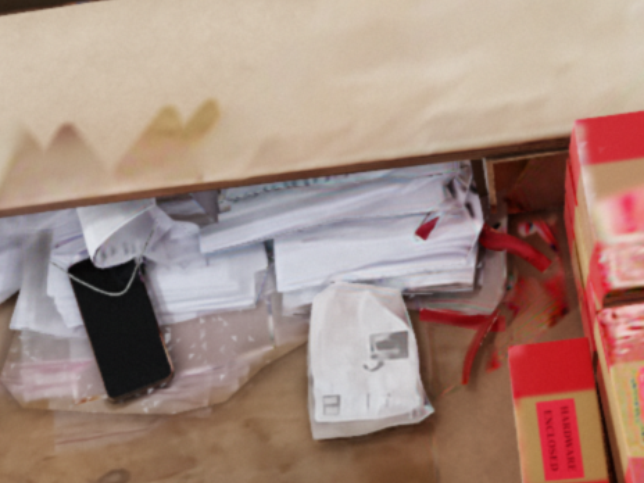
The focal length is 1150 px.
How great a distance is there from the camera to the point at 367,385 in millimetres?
1230

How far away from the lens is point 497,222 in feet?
4.22

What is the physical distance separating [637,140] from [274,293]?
17.27 inches

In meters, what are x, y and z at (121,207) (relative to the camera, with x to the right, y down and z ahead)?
(-0.219, -0.037, 1.270)

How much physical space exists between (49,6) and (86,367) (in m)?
0.52

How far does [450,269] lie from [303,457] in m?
0.26

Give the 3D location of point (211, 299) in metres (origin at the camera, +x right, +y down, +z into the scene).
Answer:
(-0.124, 0.065, 1.301)

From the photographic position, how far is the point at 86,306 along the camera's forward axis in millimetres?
1317

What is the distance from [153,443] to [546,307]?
458mm

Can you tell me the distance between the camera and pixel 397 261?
126.0 centimetres

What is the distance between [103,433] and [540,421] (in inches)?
19.78

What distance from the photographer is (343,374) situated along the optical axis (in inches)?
48.71

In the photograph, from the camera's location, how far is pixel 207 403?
4.136 ft

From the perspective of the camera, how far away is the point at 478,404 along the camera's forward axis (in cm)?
122.0

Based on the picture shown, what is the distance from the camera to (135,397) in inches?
50.41

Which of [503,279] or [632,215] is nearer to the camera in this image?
[632,215]

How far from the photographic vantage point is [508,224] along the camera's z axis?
1.30 m

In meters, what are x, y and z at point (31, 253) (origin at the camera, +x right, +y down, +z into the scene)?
(-0.343, 0.014, 1.374)

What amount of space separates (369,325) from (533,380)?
227 mm
